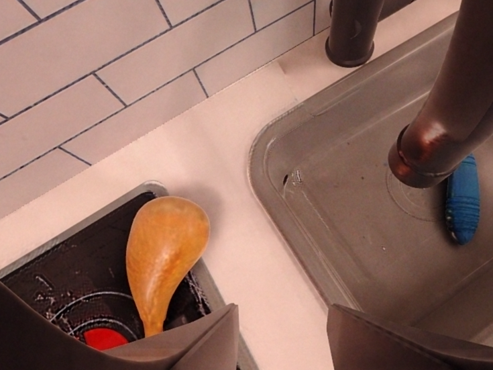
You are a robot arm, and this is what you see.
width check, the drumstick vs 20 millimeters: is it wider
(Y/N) Y
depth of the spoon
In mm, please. 241
